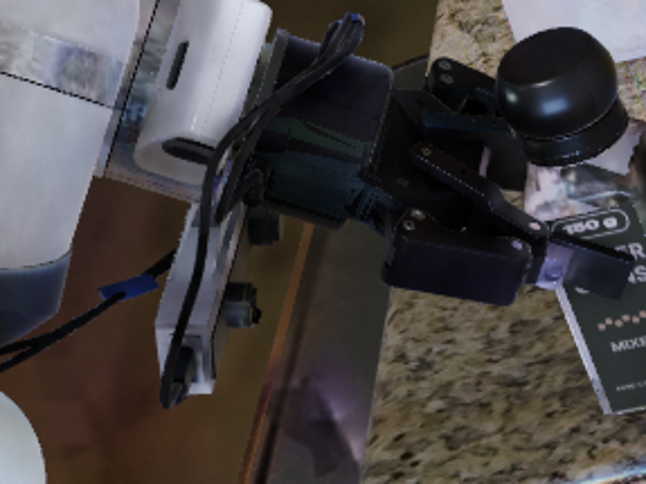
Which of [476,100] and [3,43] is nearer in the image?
[3,43]

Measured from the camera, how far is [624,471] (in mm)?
2084

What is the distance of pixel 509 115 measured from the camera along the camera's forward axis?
2.01 metres

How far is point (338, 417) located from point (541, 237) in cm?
77.0

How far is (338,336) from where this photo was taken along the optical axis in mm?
2850

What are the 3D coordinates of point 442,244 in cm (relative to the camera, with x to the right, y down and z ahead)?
(5.0, 0.1, 199.7)

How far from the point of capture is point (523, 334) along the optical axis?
219.2 cm

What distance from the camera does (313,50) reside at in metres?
2.04

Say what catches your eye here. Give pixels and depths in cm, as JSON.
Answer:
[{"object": "bottle", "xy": [631, 201], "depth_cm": 201.8}]

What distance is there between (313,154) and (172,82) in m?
0.07

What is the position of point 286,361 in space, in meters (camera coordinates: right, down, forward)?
(-0.021, 0.071, 2.849)

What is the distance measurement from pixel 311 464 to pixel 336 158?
0.75 meters

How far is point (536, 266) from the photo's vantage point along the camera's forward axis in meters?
2.02

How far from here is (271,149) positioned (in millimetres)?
2019

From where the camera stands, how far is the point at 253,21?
6.472 ft
